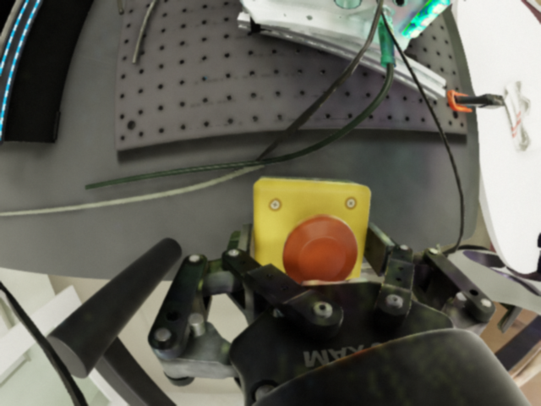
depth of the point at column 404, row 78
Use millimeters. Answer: 214 millimeters.
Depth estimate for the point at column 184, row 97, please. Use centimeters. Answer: Depth: 22.4 centimeters.
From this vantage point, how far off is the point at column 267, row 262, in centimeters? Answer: 14.4 centimeters.
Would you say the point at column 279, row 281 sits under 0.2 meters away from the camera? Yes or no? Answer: Yes
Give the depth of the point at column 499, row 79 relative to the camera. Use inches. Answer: 11.5 inches or so.
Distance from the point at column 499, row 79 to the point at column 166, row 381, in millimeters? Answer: Best guess: 2187 millimeters.
